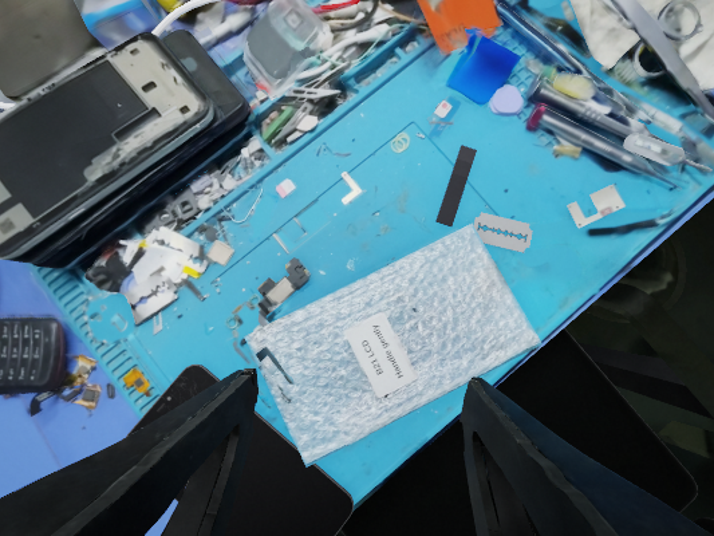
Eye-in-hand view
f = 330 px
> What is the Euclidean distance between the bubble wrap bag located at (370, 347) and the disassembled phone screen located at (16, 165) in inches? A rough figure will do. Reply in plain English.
A straight line from the bubble wrap bag located at (370, 347) to the disassembled phone screen located at (16, 165) would be 9 inches long.
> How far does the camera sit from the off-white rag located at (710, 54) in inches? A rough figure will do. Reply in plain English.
The picture puts the off-white rag located at (710, 54) at a depth of 8 inches.
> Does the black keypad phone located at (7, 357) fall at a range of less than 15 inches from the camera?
yep
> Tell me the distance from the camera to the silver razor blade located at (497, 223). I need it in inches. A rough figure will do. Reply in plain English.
The camera depth at the silver razor blade located at (497, 223) is 9 inches.
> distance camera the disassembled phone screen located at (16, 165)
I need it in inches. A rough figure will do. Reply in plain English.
Seen from the camera, the disassembled phone screen located at (16, 165) lies at a depth of 8 inches.
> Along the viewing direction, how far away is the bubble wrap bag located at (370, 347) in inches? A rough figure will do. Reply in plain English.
Seen from the camera, the bubble wrap bag located at (370, 347) lies at a depth of 9 inches.
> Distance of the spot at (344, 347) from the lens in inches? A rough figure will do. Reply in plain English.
The camera is separated from the spot at (344, 347) by 9 inches.
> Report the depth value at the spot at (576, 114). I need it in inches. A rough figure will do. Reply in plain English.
The range from the camera to the spot at (576, 114) is 9 inches.
